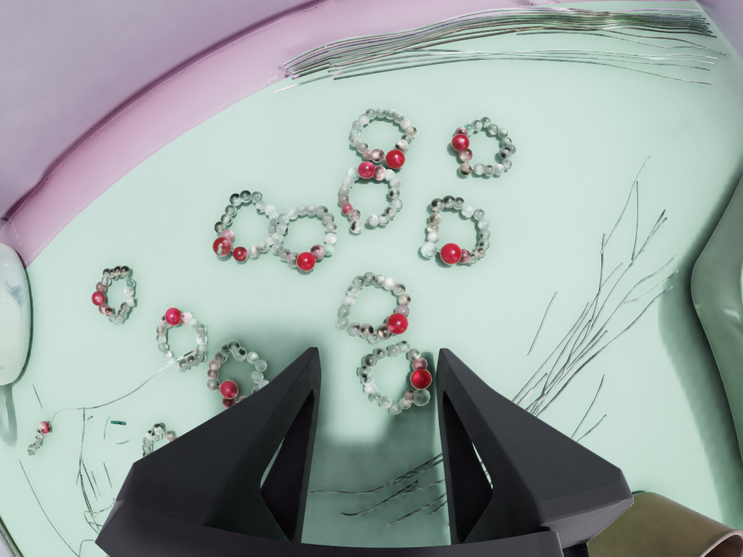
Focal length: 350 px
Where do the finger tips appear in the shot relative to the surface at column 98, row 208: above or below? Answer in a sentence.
The finger tips appear below the surface at column 98, row 208 in the shot.
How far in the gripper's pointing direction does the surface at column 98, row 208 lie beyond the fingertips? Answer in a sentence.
The fingertips would draw even with the surface at column 98, row 208 after a forward move of 46 mm.
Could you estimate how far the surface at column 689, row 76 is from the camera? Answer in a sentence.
The surface at column 689, row 76 is at a depth of 135 mm.
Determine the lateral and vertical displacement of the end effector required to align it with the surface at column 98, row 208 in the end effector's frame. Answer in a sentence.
For a straight-on approach to the surface at column 98, row 208, shift the end effector 144 mm to the left and 47 mm up.
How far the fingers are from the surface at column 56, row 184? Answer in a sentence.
The surface at column 56, row 184 is located 211 mm from the end effector's fingertips.
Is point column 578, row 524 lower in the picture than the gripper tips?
Yes.
